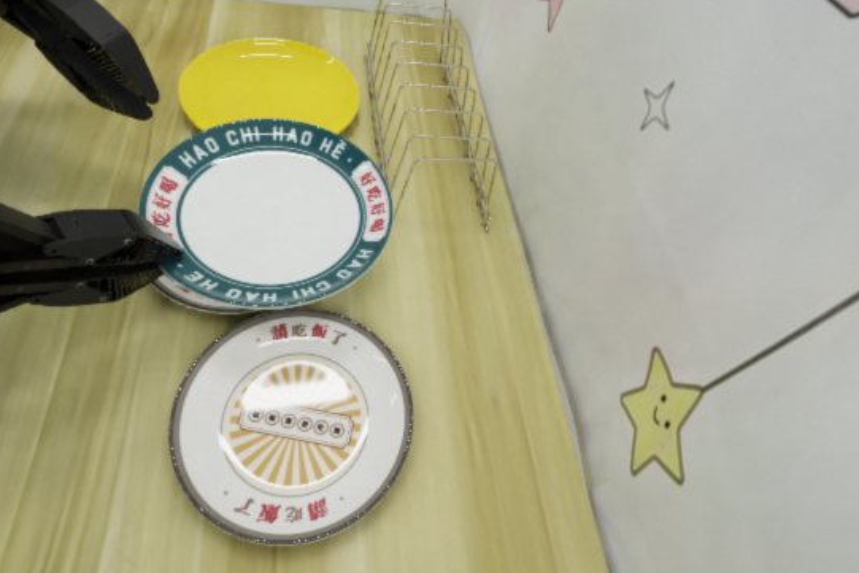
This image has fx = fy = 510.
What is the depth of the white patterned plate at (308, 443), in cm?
36.2
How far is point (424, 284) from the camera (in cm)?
48.8
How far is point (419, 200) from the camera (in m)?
0.549
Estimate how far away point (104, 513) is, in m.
0.342
